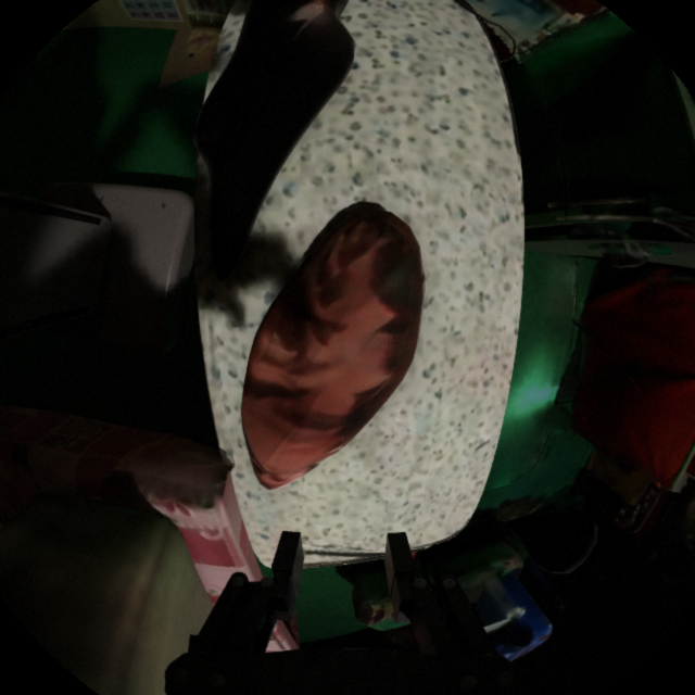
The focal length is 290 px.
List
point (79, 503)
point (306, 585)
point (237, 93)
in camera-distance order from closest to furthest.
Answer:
point (237, 93) < point (79, 503) < point (306, 585)

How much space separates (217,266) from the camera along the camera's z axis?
195 millimetres

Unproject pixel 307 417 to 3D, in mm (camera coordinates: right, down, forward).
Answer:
(-31, 55, 227)

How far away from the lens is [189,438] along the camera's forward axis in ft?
3.085

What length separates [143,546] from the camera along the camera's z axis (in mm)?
156

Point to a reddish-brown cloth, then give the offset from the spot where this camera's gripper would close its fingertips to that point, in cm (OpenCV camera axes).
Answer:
[325, 313], offset (-1.4, -10.5, 10.7)

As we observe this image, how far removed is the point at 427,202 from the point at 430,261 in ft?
0.171

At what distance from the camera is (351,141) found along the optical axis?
0.667 feet

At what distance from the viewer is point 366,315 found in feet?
0.666

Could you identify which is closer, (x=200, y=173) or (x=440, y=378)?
(x=200, y=173)

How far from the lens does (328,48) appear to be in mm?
135

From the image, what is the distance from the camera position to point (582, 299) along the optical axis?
115.2 centimetres

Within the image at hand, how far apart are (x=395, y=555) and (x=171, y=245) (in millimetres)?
661

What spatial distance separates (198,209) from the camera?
19.9 cm

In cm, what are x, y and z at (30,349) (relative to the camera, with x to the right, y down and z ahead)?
(-131.1, 0.7, 71.0)

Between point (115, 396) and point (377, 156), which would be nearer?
point (377, 156)

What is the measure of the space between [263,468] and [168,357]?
812 millimetres

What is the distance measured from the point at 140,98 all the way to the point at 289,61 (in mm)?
1091
